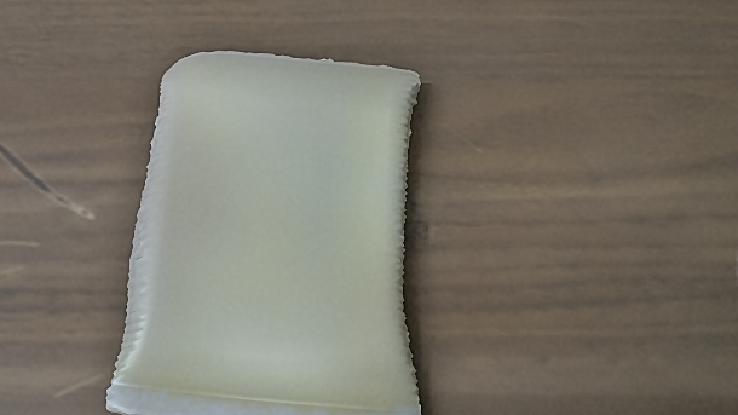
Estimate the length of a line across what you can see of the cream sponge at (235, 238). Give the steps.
True size ≈ 7.3 cm
Endpoints: (134, 231), (403, 252)
Size in the image = sqrt((403 - 134)^2 + (252 - 231)^2) = 270 px
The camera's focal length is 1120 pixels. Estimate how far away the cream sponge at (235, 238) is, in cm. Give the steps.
Distance from the camera = focal length * true size / size in the image = 1120 * 7.3 / 270 = 30.3 cm
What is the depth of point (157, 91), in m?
0.341
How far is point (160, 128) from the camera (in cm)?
31.8
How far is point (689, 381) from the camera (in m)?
0.301
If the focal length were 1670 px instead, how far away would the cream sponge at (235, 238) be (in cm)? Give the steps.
Distance from the camera = focal length * true size / size in the image = 1670 * 7.3 / 270 = 45.2 cm
